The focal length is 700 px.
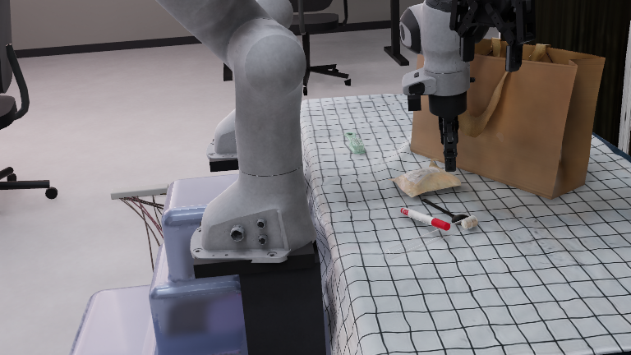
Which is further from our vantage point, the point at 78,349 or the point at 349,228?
the point at 78,349

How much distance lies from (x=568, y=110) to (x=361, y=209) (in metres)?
0.46

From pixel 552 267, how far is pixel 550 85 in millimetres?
387

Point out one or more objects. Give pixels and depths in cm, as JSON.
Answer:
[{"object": "clear tube", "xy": [388, 253], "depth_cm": 117.4}]

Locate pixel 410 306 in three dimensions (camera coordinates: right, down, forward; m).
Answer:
(0.142, 0.193, 1.042)

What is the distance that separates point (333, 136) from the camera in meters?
1.82

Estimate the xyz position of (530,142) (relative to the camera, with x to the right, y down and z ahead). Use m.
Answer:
(0.429, -0.070, 1.391)

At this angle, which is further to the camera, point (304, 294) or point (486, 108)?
point (486, 108)

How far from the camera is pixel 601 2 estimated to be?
2.15m

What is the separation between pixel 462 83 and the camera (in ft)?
4.35

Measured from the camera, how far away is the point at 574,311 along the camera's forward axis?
1.01 metres

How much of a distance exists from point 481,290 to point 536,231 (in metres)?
0.23

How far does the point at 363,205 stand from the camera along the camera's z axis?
140.4cm

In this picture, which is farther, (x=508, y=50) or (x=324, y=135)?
(x=324, y=135)

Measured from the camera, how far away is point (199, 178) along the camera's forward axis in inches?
60.52

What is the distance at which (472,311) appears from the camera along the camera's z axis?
1024 millimetres

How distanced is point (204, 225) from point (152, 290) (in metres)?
0.31

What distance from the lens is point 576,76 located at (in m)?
1.36
